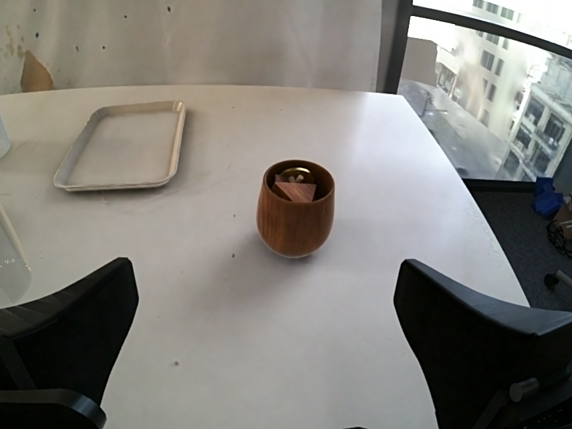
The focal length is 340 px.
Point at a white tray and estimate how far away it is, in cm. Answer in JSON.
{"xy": [121, 132], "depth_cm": 51.5}
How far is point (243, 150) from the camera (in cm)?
48.3
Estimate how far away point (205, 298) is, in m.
0.29
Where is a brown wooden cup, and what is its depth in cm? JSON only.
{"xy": [288, 224], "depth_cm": 28.5}
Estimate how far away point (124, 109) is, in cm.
56.6
